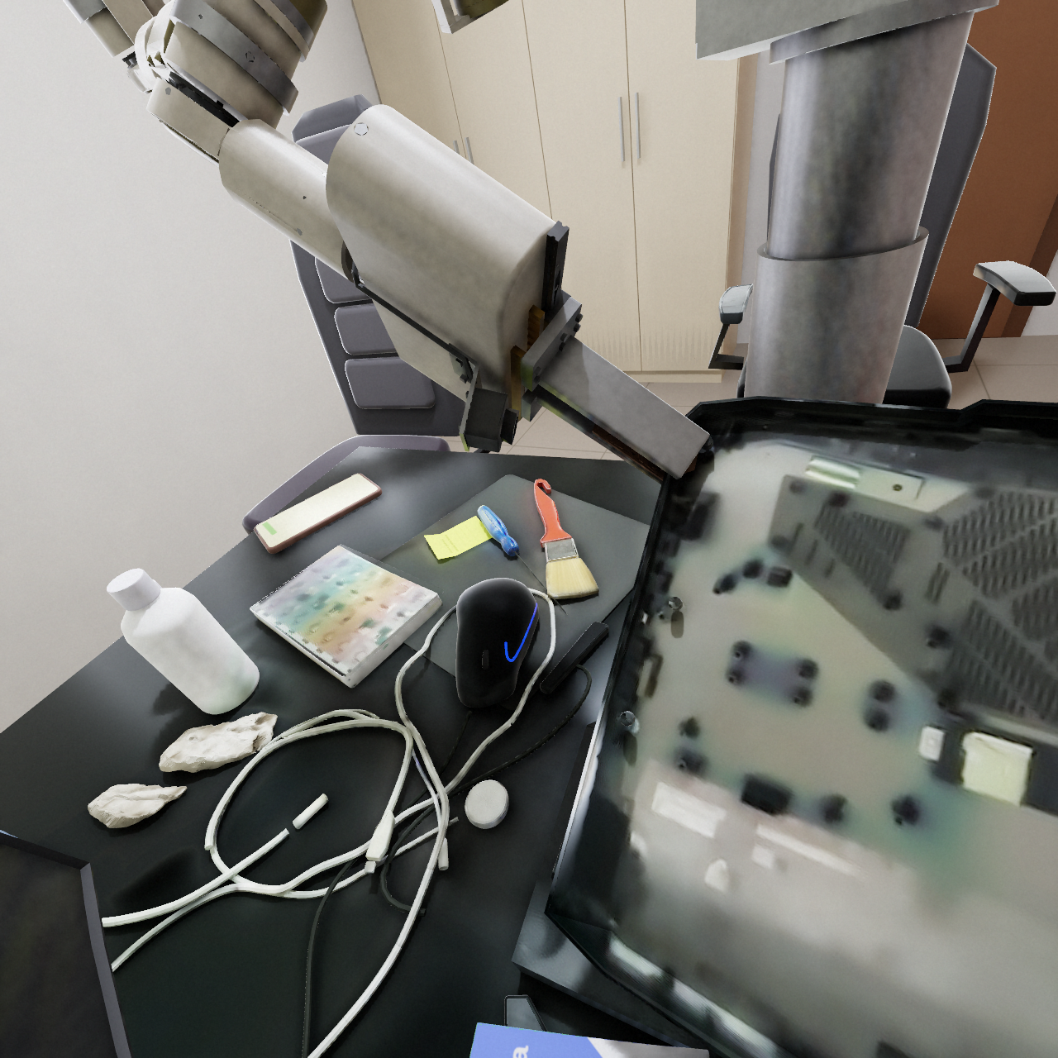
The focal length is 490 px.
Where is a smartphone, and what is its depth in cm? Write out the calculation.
Location: (297, 519)
Edge pixels: (261, 541), (373, 482)
Span in the image = √((373 - 261)² + (541 - 482)²) = 127 px
True span ≈ 15.7 cm
Distance = focal length · true span / span in the image = 490 · 15.7 / 127 = 60.6 cm
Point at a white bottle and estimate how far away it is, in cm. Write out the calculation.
Location: (165, 617)
Edge pixels: (118, 576), (243, 701)
Span in the image = √((243 - 118)² + (701 - 576)²) = 177 px
True span ≈ 14.2 cm
Distance = focal length · true span / span in the image = 490 · 14.2 / 177 = 39.3 cm
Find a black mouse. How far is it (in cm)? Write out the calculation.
Location: (512, 624)
Edge pixels: (496, 703), (498, 578)
Span in the image = √((498 - 496)² + (703 - 578)²) = 125 px
True span ≈ 10.2 cm
Distance = focal length · true span / span in the image = 490 · 10.2 / 125 = 40.0 cm
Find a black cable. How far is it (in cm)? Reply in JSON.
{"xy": [307, 985], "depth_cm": 26.0}
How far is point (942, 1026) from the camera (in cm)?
15.9
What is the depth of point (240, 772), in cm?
37.3
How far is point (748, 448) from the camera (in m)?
0.23
